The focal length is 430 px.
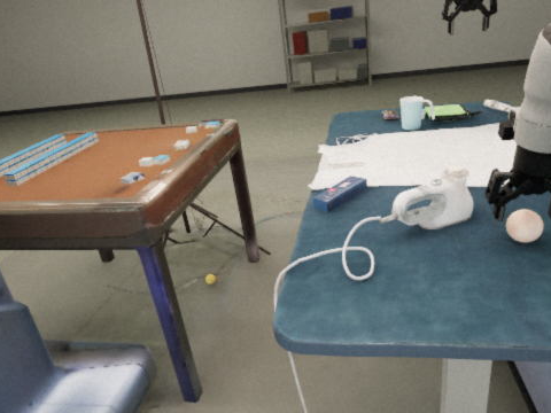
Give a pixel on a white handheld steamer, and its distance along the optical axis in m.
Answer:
[445, 212], 0.878 m

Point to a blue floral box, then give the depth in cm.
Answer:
(347,189), 104.7 cm

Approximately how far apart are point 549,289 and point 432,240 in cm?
22.3

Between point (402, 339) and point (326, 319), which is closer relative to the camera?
point (402, 339)

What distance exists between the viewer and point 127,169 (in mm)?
1602

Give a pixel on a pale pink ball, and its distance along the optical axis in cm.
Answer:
(528,219), 77.0 cm

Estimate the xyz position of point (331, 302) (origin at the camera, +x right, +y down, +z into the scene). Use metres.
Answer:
(0.092, 0.159, 0.717)

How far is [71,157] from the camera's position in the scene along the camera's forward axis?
1840mm

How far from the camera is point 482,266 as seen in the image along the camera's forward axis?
29.49 inches

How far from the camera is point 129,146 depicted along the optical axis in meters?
1.894

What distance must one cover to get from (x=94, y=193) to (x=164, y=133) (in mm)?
675

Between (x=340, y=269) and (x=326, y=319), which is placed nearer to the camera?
(x=326, y=319)

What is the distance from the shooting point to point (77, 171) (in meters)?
1.654

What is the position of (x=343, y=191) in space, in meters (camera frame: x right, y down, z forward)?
(0.165, -0.037, 1.044)

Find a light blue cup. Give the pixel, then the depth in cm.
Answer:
(413, 110), 146.8 cm

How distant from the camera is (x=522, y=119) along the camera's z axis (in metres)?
0.668

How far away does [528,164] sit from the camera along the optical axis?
69.5 centimetres

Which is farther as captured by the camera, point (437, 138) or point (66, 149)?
point (66, 149)

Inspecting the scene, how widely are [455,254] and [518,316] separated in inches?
7.14

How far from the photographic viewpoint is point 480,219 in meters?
0.894

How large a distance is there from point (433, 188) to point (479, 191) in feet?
0.756
